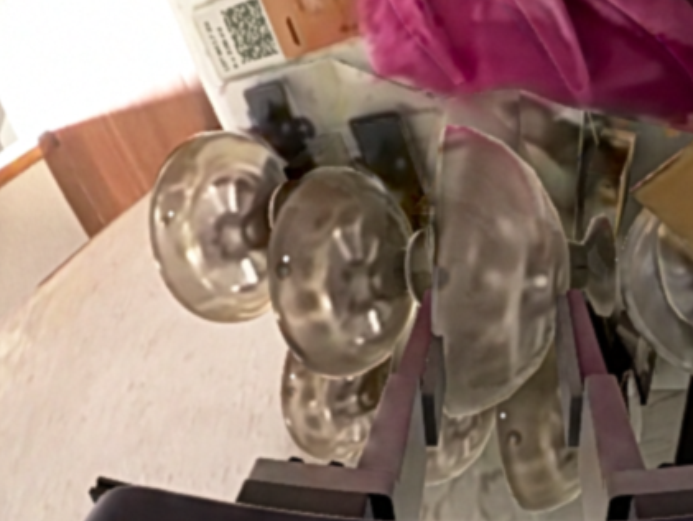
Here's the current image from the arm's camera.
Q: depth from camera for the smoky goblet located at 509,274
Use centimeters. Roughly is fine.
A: 17 cm
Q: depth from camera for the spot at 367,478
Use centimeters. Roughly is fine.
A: 11 cm
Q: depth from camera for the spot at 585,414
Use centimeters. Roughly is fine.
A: 13 cm
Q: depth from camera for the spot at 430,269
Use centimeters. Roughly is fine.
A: 28 cm
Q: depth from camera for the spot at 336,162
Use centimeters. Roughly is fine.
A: 32 cm
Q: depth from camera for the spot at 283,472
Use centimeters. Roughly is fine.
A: 11 cm
